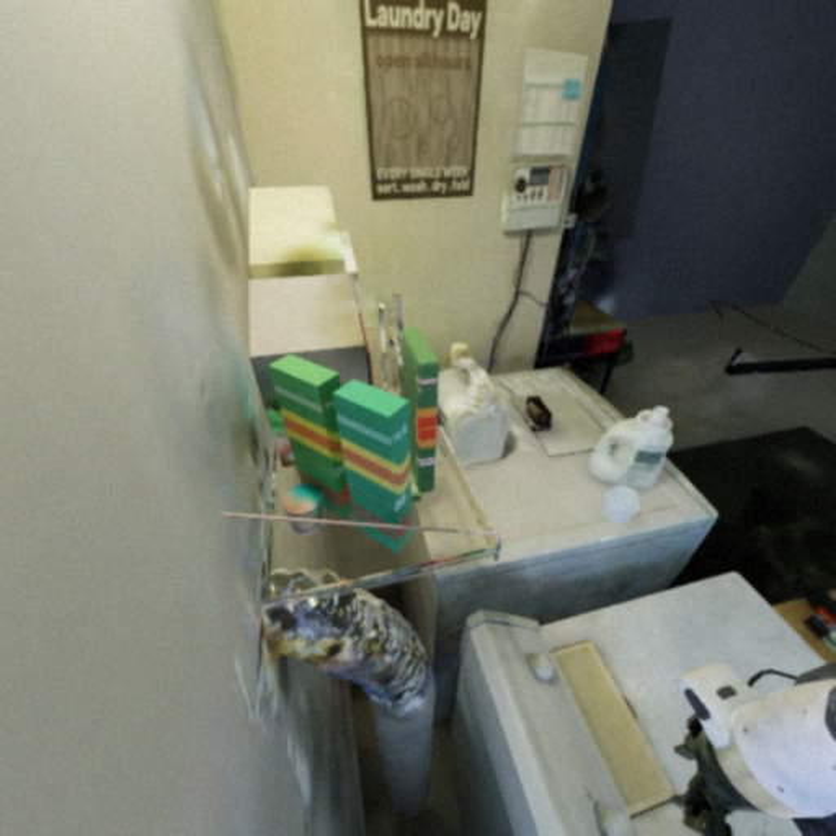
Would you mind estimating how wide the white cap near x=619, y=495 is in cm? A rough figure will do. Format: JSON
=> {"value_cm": 8}
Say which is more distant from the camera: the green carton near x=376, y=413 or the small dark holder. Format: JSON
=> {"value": "small dark holder"}
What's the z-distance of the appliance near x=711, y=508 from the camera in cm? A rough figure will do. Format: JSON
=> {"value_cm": 87}
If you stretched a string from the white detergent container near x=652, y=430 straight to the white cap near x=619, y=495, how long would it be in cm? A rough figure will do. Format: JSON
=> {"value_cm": 16}
